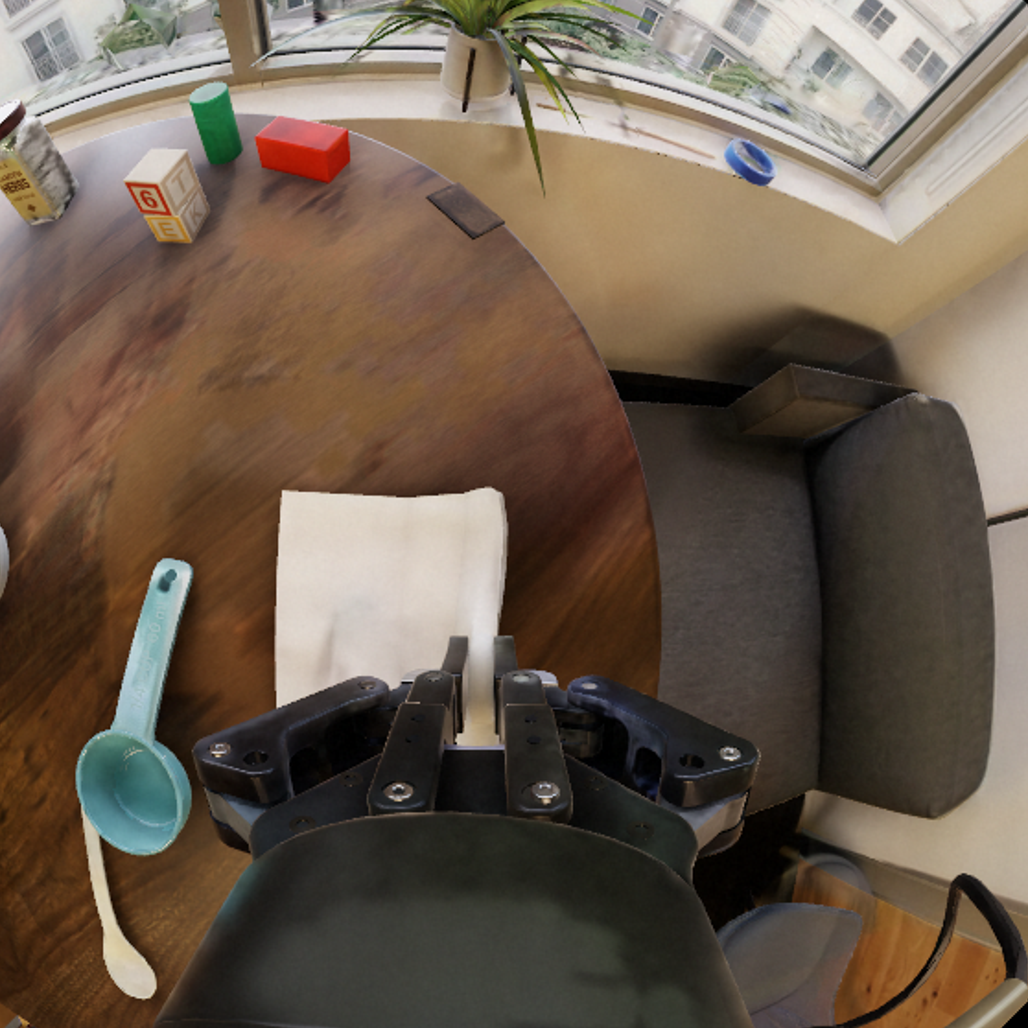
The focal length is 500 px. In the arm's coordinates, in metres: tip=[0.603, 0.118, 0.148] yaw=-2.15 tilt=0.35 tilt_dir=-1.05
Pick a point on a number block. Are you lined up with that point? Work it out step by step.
Number block: at (164, 170)
Going straight down, the gripper lands at: (465, 649)
Gap right in the picture ≈ -0.187 m
Gap up in the picture ≈ 0.247 m
Picture right, in the arm's axes = (cos(yaw), sin(yaw)) = (cos(-2.15), sin(-2.15)) = (-0.547, -0.837)
Picture up, in the arm's axes = (-sin(yaw), cos(yaw)) = (0.837, -0.547)
Move = gap right × picture right + gap up × picture up = -0.187 × (-0.547, -0.837) + 0.247 × (0.837, -0.547) = (0.309, 0.021) m
Goal = tip + move = (0.603, 0.118) + (0.309, 0.021) = (0.912, 0.139) m
Distance to move = √(0.309² + 0.021²) = 0.310 m
Lined up (within 0.02 m)? 0.310 ≥ 0.02, so no
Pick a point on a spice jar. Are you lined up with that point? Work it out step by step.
Spice jar: at (52, 192)
Going straight down, the gripper lands at: (465, 649)
Gap right in the picture ≈ -0.326 m
Gap up in the picture ≈ 0.294 m
Picture right, in the arm's axes = (cos(yaw), sin(yaw)) = (cos(-2.15), sin(-2.15)) = (-0.547, -0.837)
Picture up, in the arm's axes = (-sin(yaw), cos(yaw)) = (0.837, -0.547)
Move = gap right × picture right + gap up × picture up = -0.326 × (-0.547, -0.837) + 0.294 × (0.837, -0.547) = (0.424, 0.112) m
Goal = tip + move = (0.603, 0.118) + (0.424, 0.112) = (1.027, 0.230) m
Distance to move = √(0.424² + 0.112²) = 0.439 m
Lined up (within 0.02 m)? 0.439 ≥ 0.02, so no
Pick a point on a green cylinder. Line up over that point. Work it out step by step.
Green cylinder: at (216, 122)
Going straight down, the gripper lands at: (465, 649)
Gap right in the picture ≈ -0.183 m
Gap up in the picture ≈ 0.320 m
Picture right, in the arm's axes = (cos(yaw), sin(yaw)) = (cos(-2.15), sin(-2.15)) = (-0.547, -0.837)
Picture up, in the arm's axes = (-sin(yaw), cos(yaw)) = (0.837, -0.547)
Move = gap right × picture right + gap up × picture up = -0.183 × (-0.547, -0.837) + 0.320 × (0.837, -0.547) = (0.368, -0.022) m
Goal = tip + move = (0.603, 0.118) + (0.368, -0.022) = (0.971, 0.096) m
Distance to move = √(0.368² + (-0.022)²) = 0.369 m
Lined up before the move (within 0.02 m)? 0.369 ≥ 0.02, so no
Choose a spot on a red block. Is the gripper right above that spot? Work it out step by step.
Red block: at (323, 161)
Going straight down, the gripper lands at: (465, 649)
Gap right in the picture ≈ -0.101 m
Gap up in the picture ≈ 0.289 m
Picture right, in the arm's axes = (cos(yaw), sin(yaw)) = (cos(-2.15), sin(-2.15)) = (-0.547, -0.837)
Picture up, in the arm's axes = (-sin(yaw), cos(yaw)) = (0.837, -0.547)
Move = gap right × picture right + gap up × picture up = -0.101 × (-0.547, -0.837) + 0.289 × (0.837, -0.547) = (0.297, -0.074) m
Goal = tip + move = (0.603, 0.118) + (0.297, -0.074) = (0.900, 0.044) m
Distance to move = √(0.297² + (-0.074)²) = 0.306 m
Lined up (within 0.02 m)? 0.306 ≥ 0.02, so no
